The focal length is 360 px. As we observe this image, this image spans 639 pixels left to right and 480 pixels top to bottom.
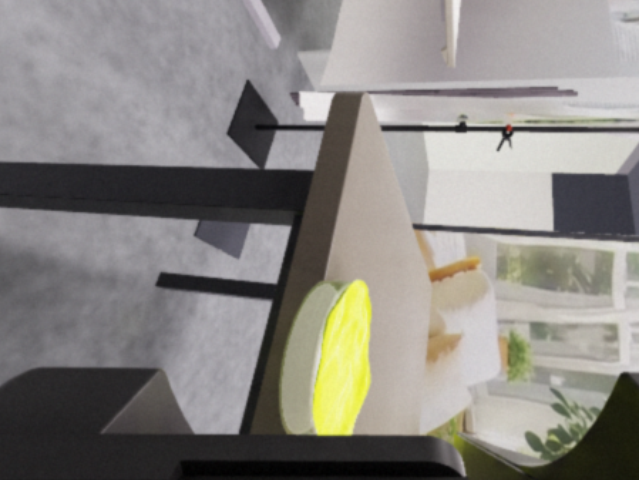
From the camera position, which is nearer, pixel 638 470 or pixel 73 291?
pixel 638 470

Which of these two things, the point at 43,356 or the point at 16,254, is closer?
the point at 16,254

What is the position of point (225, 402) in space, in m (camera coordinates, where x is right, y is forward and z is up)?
(-0.301, 1.429, -0.572)

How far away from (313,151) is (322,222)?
173.4 cm

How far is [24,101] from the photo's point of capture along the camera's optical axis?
785 millimetres

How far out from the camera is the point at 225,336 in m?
1.39

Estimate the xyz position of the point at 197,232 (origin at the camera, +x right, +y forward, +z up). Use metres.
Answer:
(-0.346, 1.202, 0.034)

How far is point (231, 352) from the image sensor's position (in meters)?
1.43

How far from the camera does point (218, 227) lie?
50.65 inches

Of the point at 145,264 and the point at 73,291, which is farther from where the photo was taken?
the point at 145,264

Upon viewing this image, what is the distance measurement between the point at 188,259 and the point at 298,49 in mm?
1102

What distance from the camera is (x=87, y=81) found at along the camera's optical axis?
87.6 cm

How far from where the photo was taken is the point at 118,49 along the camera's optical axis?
3.042 ft

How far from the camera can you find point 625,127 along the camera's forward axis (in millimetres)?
899

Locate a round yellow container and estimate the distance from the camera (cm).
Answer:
(319, 342), 17.9 cm

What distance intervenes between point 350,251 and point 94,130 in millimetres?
853

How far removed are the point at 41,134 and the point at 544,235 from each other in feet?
3.87

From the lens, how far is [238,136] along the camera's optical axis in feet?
4.37
